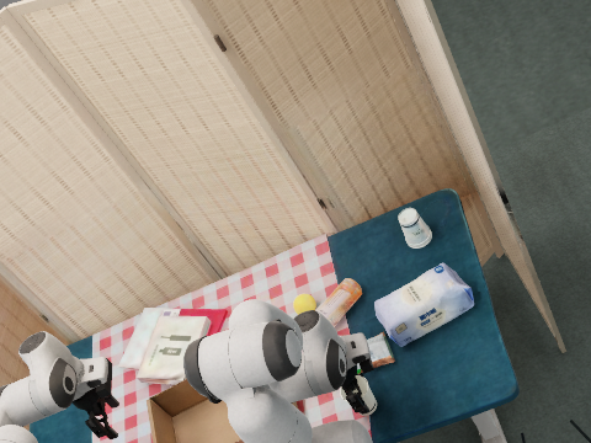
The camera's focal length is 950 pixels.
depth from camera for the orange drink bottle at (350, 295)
Approximately 2.53 m.

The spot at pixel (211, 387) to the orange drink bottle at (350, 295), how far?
Approximately 0.90 m.

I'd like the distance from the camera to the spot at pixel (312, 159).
Approximately 2.65 m.

